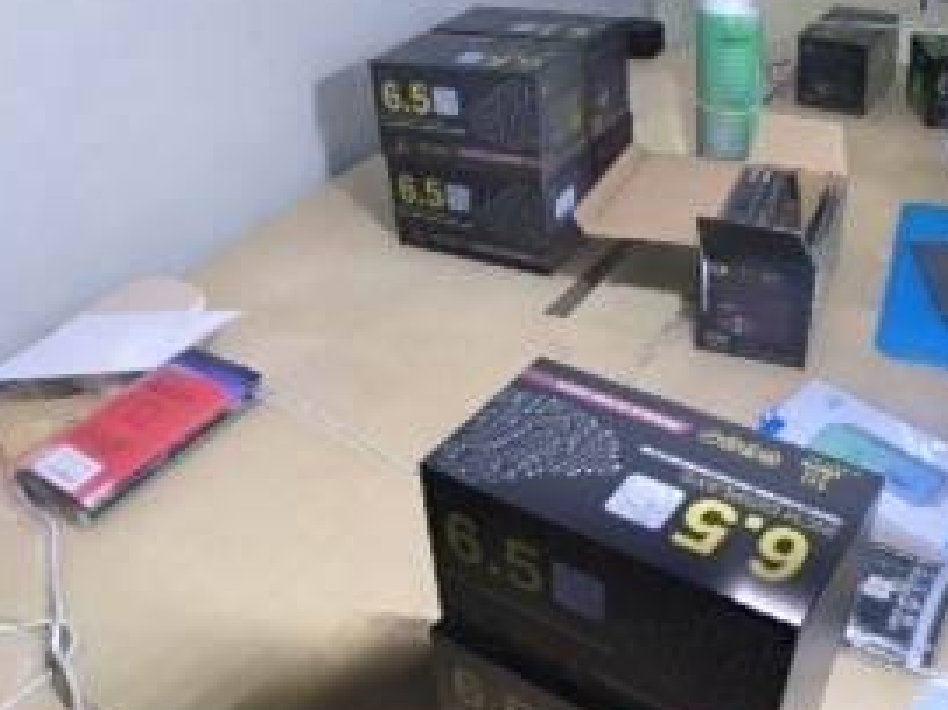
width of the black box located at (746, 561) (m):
0.132
